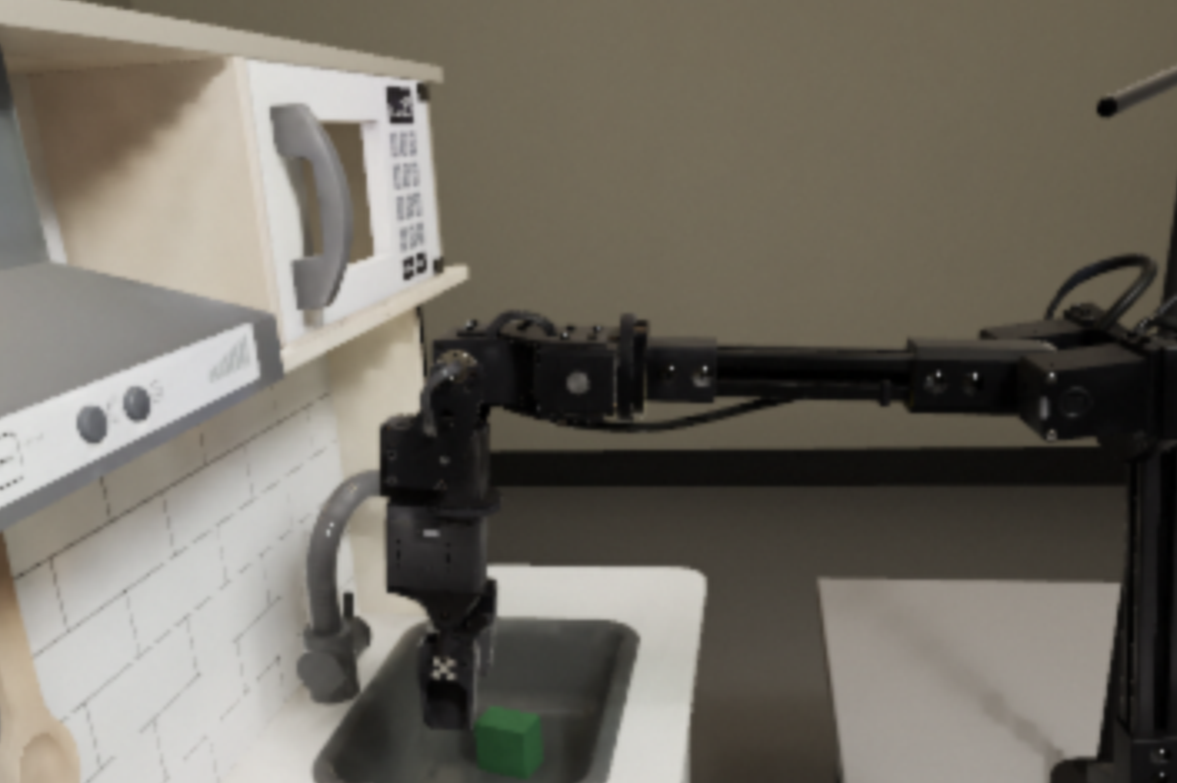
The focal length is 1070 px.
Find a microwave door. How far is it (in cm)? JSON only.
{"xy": [378, 154], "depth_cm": 63.3}
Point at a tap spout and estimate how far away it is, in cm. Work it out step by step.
Pixel: (325, 544)
Endpoints: (313, 629), (356, 473)
Size in the image = √((356 − 313)² + (629 − 473)²) = 162 px
Physical size ≈ 10.8 cm
Distance from the camera = focal length × physical size / size in the image = 1070 × 10.8 / 162 = 71.3 cm
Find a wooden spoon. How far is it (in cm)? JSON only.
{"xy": [35, 778], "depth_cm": 44.9}
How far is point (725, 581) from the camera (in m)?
2.27
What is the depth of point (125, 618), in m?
0.54
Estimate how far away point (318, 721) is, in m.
0.70
